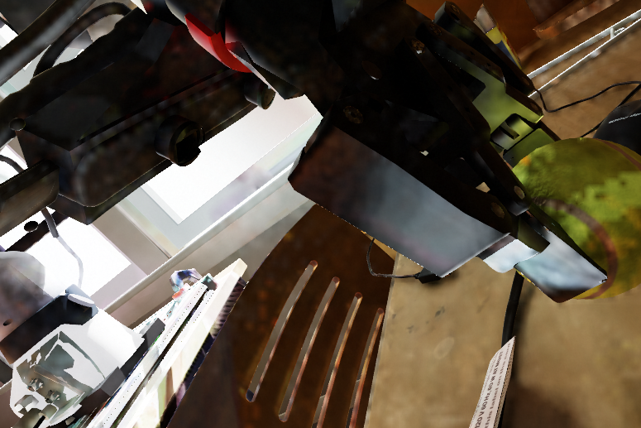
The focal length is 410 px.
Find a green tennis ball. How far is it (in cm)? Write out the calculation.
Pixel: (638, 206)
Edges: (570, 138), (639, 283)
Span in pixels = √((639 − 570)² + (283 − 138)²) = 161 px
Actual span ≈ 5.6 cm
Depth = focal length × actual span / span in pixels = 410 × 5.6 / 161 = 14.3 cm
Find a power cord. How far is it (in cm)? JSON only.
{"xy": [483, 425], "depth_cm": 16.9}
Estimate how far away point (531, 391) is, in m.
0.200
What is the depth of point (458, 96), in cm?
13.3
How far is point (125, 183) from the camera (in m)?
0.162
